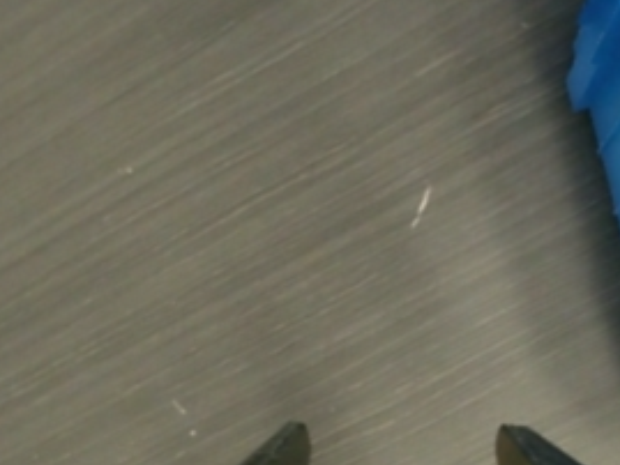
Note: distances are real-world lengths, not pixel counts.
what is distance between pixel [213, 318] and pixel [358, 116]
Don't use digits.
fourteen centimetres
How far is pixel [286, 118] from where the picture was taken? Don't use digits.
thirty-three centimetres
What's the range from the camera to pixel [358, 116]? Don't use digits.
thirty-two centimetres
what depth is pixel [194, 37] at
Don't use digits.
thirty-five centimetres
